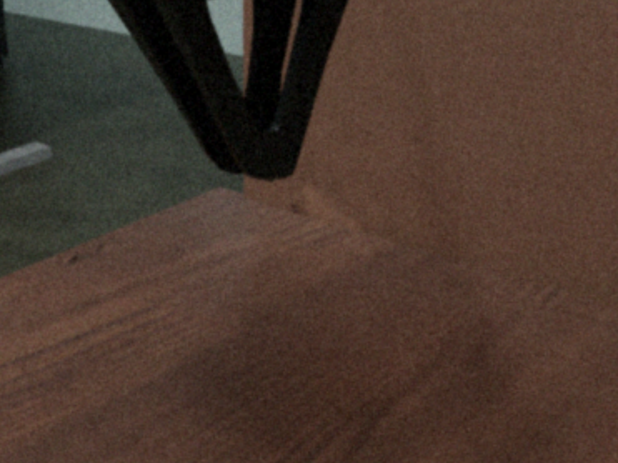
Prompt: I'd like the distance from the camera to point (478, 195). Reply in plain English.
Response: It's about 690 millimetres away.

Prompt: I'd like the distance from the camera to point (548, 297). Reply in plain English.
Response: It's about 668 millimetres away.

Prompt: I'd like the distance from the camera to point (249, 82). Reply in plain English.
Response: It's about 366 millimetres away.

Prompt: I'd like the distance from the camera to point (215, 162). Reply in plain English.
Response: It's about 357 millimetres away.

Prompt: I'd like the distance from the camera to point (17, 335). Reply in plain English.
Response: It's about 605 millimetres away.

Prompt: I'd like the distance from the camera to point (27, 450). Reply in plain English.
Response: It's about 502 millimetres away.

